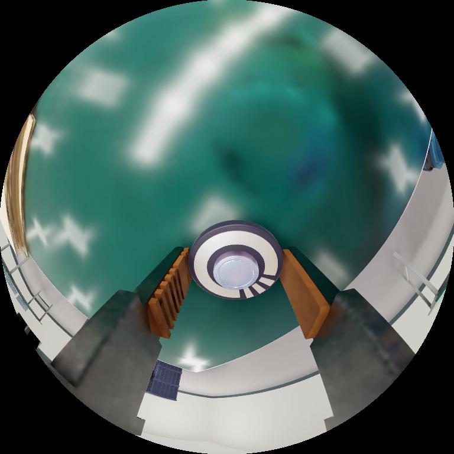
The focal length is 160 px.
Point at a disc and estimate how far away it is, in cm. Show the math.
Location: (223, 270)
Edges: (188, 259), (283, 259)
Span in pixels = 283 - 188 = 95 px
Real span: about 4.0 cm
Distance from the camera = focal length * real span / span in pixels = 160 * 4.0 / 95 = 6.7 cm
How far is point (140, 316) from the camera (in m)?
0.03
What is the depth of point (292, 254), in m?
0.06
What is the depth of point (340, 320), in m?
0.03
